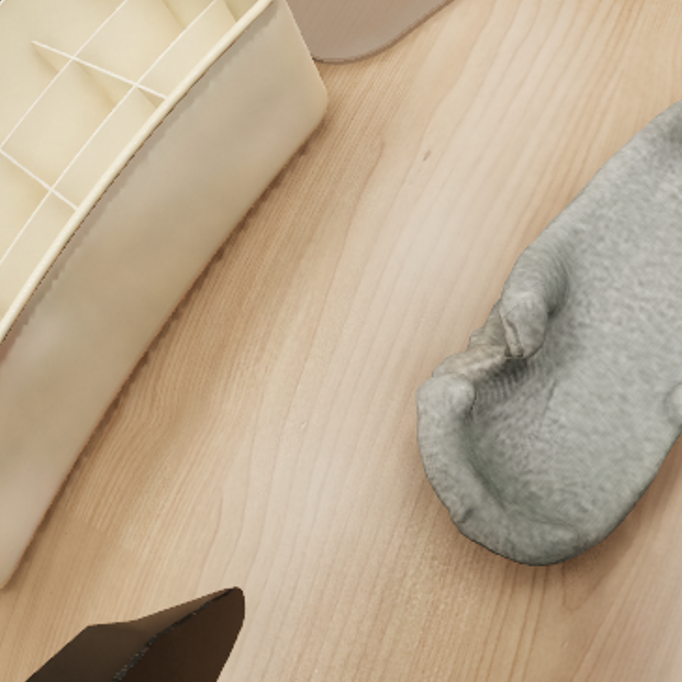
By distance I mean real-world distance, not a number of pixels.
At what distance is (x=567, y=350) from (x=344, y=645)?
121 mm

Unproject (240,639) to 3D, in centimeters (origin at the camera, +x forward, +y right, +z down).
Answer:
(22.4, -3.9, 10.3)

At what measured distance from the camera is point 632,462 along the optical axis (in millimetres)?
181

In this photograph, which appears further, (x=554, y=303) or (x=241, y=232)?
(x=241, y=232)

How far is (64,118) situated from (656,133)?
10.82 inches

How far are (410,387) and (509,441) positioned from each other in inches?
1.79

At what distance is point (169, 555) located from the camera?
0.245 meters

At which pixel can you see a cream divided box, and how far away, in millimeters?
(156,56), 341 millimeters

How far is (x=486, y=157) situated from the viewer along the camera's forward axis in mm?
256

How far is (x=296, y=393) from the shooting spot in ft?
0.815

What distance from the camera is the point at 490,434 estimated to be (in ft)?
0.659

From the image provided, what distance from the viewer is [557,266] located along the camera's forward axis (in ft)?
0.666

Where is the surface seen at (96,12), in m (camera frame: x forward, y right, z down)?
(0.355, -0.149, -0.191)

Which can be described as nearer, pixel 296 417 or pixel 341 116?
pixel 296 417

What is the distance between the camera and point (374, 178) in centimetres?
27.1

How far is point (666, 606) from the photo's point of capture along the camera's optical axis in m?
0.177

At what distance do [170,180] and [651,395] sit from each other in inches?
7.03

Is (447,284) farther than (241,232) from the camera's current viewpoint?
No
